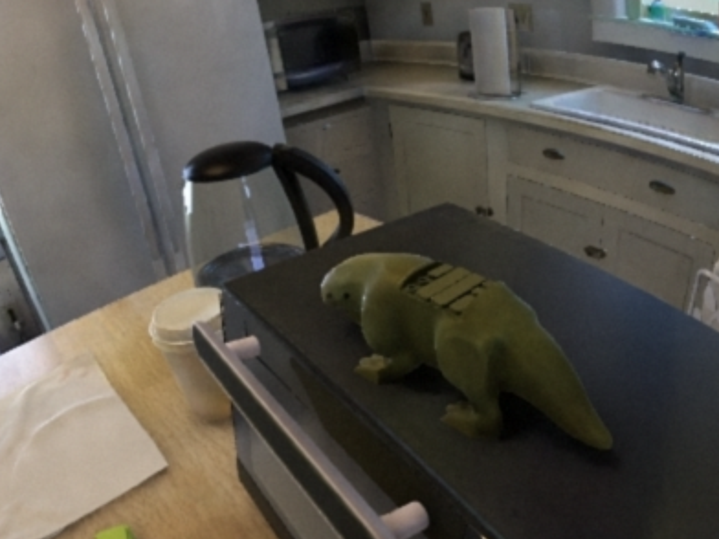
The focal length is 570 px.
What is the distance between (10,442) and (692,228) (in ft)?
5.061

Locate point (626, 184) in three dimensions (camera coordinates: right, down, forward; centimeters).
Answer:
(74.0, -25.5, 147.3)

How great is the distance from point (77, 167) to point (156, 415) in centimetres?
115.4

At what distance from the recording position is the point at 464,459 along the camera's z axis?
224mm

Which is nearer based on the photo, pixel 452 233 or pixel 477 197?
pixel 452 233

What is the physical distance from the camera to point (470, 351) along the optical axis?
224 mm

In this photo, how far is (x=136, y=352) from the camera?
682 millimetres

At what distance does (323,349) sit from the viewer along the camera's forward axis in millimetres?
301

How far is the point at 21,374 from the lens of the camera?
25.98 inches

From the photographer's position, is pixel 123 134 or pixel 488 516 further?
pixel 123 134

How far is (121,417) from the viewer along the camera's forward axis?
0.565 meters

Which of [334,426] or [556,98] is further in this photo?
[556,98]

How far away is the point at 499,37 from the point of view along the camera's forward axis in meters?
1.697

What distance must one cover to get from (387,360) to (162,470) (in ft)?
1.078

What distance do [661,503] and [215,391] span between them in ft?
1.419

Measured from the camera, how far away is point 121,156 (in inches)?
58.98

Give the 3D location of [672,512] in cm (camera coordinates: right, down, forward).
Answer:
(12.7, 8.6, 18.8)
